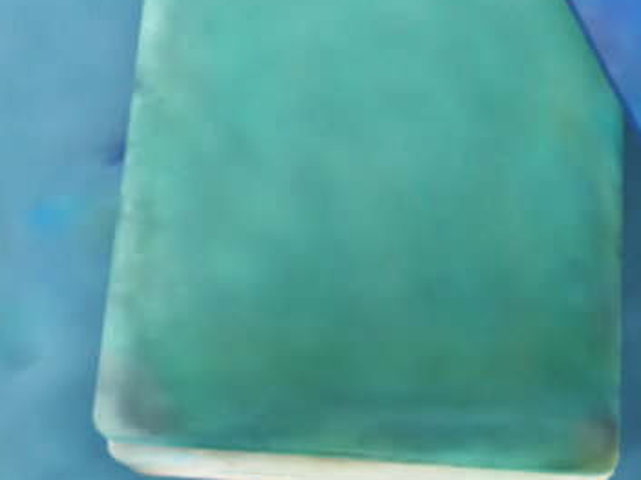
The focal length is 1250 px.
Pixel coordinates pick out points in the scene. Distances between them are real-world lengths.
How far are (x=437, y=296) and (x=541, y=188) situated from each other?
0.022 metres

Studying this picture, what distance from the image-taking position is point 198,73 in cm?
18.5

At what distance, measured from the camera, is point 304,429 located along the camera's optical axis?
0.169 metres

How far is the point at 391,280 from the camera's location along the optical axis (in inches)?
6.88

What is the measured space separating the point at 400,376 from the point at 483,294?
0.016 meters

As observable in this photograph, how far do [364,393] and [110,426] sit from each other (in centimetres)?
3.4

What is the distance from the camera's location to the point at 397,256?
6.92 inches

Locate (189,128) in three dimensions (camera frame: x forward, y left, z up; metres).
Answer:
(0.182, 0.019, 0.016)

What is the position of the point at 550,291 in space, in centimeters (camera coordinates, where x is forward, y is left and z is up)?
(17.4, -3.2, -0.7)

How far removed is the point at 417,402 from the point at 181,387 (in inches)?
1.26

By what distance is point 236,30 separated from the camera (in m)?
0.186

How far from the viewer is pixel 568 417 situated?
169mm

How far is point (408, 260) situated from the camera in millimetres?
176

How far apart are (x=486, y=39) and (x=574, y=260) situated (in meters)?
0.036

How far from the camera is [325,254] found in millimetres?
176

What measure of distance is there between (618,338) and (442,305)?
0.97 inches

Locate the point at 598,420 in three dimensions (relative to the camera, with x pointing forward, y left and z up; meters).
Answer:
(0.169, -0.037, -0.024)

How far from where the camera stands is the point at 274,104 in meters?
0.183
